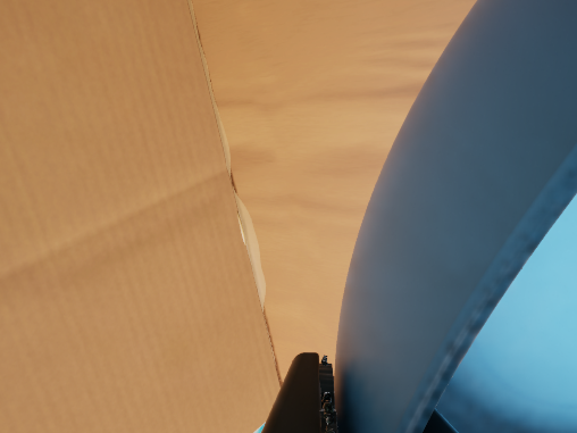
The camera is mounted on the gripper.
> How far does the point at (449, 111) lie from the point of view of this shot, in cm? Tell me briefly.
I'd say 6.4 centimeters.
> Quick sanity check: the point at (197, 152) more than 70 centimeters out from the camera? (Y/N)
N
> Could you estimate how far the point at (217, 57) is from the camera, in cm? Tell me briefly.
40.7 centimeters or so.
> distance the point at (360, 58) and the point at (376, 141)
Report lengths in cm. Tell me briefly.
Estimated: 4.6 centimeters.
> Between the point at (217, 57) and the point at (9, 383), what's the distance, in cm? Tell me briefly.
approx 23.2 centimeters
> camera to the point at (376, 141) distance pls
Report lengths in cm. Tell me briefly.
Around 34.8 centimeters.
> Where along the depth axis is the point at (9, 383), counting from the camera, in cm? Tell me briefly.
I'd say 33.4 centimeters.
